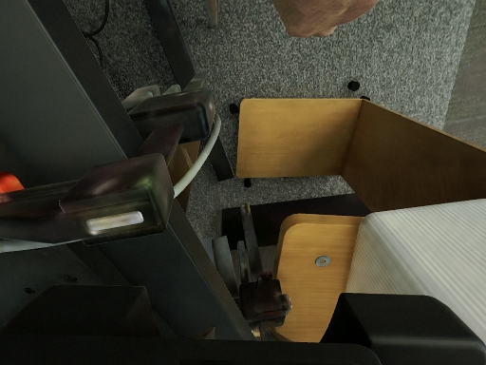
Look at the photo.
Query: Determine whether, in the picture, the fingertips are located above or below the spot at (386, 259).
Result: In the picture, the fingertips are below the spot at (386, 259).
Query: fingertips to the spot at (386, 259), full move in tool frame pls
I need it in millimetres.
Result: Move the gripper 138 millimetres to the right, 15 millimetres down and 91 millimetres forward.
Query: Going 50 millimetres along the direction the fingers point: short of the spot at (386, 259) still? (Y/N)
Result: Y
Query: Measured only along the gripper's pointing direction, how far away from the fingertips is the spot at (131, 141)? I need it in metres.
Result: Something like 0.009 metres.
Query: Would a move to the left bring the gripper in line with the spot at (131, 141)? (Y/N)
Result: Y
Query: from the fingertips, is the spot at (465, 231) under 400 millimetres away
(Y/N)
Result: Y
